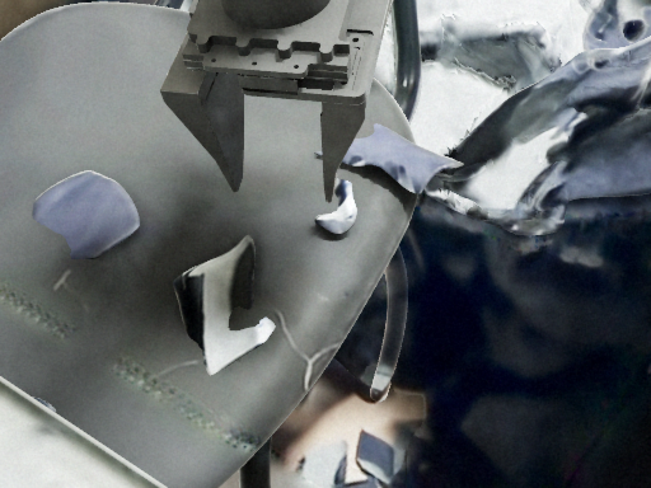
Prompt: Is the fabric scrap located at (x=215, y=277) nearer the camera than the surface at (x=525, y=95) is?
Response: yes

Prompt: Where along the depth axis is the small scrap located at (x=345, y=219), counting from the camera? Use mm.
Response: roughly 490 millimeters

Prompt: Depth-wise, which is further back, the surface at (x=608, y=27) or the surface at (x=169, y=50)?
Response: the surface at (x=608, y=27)

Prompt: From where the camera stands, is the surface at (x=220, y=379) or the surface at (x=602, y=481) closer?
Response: the surface at (x=220, y=379)

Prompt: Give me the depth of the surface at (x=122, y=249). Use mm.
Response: roughly 500 millimeters

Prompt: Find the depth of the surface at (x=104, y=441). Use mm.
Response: roughly 417 millimeters

